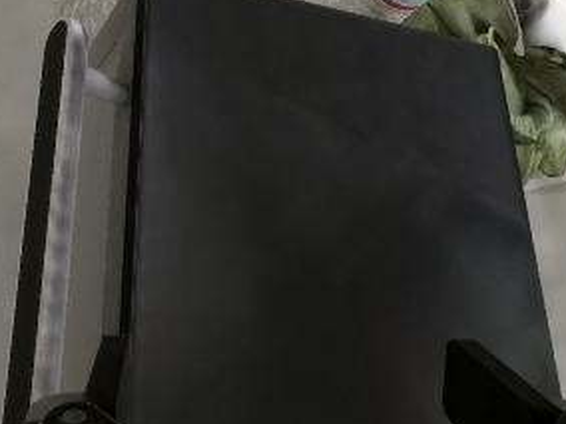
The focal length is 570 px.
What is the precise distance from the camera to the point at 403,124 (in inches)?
11.40

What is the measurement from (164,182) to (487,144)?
0.176 metres

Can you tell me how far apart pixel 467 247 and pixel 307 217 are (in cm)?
8.4

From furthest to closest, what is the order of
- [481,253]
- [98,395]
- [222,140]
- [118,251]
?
[481,253] → [222,140] → [118,251] → [98,395]

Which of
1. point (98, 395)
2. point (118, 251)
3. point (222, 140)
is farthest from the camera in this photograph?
point (222, 140)

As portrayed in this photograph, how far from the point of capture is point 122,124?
234mm

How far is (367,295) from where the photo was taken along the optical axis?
9.92 inches

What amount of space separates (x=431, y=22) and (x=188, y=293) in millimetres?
461

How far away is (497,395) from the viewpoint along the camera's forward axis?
14.2cm

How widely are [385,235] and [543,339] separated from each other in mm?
91

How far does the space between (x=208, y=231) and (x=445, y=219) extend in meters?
0.120

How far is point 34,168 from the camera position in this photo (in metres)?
0.207

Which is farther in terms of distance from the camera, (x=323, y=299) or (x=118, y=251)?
(x=323, y=299)

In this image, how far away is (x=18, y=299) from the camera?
0.193m

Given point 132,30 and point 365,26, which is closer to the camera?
point 132,30

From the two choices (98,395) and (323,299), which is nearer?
(98,395)

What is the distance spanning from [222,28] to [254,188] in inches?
2.99

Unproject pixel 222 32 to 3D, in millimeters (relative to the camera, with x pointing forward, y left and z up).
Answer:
(254, 28, 81)

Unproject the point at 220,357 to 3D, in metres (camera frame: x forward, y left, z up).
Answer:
(0.213, 0.024, -0.054)

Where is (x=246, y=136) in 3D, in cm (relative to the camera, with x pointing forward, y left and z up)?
(24.5, 1.7, 3.3)

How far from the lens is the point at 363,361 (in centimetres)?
24.2

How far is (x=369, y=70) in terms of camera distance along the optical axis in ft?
0.949

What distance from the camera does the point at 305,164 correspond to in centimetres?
25.5
